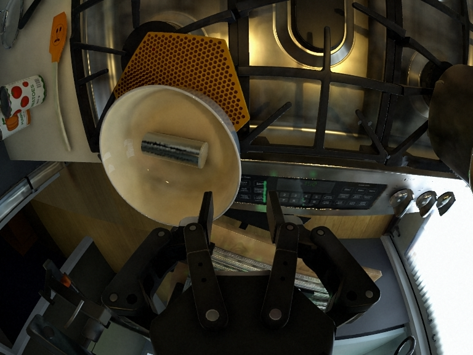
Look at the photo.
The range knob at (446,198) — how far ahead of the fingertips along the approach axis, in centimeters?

The range knob at (446,198): 6.3cm.

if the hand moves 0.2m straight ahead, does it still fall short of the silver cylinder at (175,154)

nope

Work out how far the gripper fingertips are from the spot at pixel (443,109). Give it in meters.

The fingertips are 0.269m from the spot at pixel (443,109).

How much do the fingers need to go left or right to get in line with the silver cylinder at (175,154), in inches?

About 3.0in left, I think.

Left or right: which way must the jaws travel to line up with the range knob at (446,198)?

Confirmed: right.

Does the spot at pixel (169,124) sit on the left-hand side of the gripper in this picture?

yep

